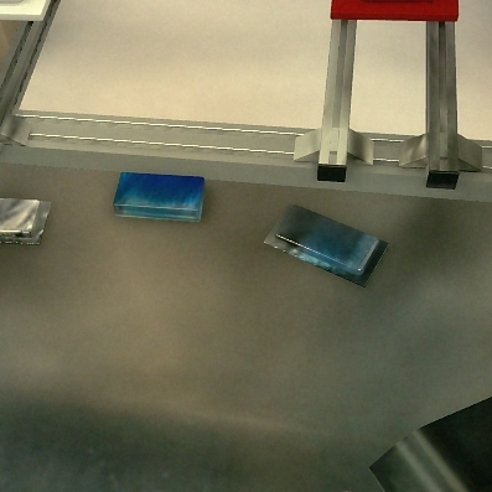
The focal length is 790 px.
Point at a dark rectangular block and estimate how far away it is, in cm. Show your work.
Position in the image: (337, 241)
Edge pixels: (277, 221), (377, 265)
Size in pixels = sqrt((377 - 277)^2 + (265 - 221)^2) = 109 px
Real size ≈ 11.5 cm
Depth = focal length * real size / size in pixels = 790 * 11.5 / 109 = 83.3 cm
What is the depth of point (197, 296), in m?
0.812
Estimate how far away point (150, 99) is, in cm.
205.7
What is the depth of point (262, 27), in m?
2.160
